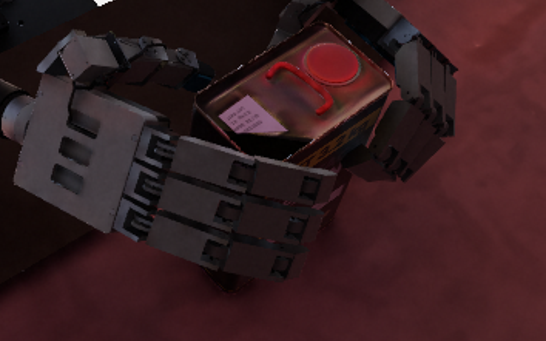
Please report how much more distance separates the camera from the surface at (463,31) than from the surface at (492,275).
approximately 20.6 centimetres
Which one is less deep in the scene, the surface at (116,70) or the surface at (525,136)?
the surface at (116,70)
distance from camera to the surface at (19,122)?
approximately 75.8 centimetres
